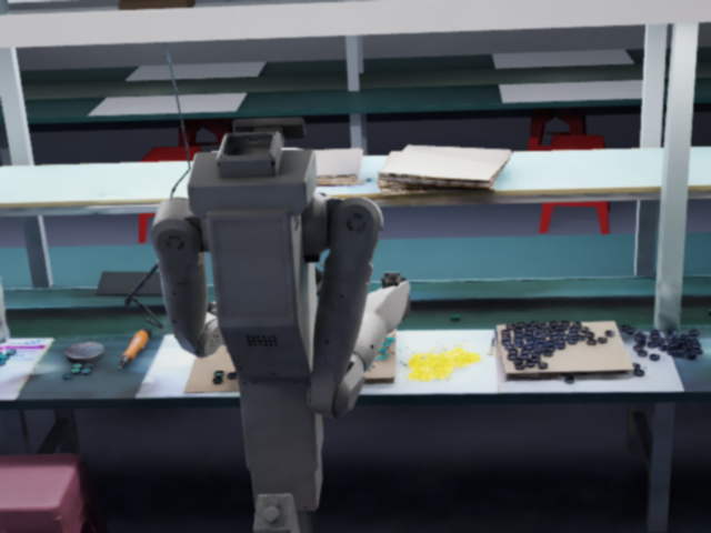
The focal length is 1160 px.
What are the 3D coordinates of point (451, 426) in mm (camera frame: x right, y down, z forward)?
(363, 606, 4360)

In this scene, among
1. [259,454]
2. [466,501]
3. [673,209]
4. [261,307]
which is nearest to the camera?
[261,307]

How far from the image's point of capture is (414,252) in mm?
4122

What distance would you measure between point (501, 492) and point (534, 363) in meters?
0.888

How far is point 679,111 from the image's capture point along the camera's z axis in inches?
125.11

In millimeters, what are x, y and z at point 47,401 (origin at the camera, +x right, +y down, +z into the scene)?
(-863, 378, 3235)

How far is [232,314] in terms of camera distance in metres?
2.601

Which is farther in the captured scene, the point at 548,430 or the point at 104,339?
the point at 548,430

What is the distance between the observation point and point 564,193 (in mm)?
3331

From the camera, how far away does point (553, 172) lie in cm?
346.8

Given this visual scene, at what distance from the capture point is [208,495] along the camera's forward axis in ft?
13.151

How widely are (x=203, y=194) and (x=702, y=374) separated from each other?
1520 mm

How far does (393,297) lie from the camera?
3.055m

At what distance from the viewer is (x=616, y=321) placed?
3.523 metres

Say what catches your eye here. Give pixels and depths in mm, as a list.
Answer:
- cardboard sheet (481,157): 3459 mm
- printed paper sheet (12,374): 3374 mm
- white board (470,375): 3225 mm

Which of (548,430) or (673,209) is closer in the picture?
(673,209)

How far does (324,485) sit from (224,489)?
1.150 feet

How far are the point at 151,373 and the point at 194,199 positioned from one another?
97.1cm
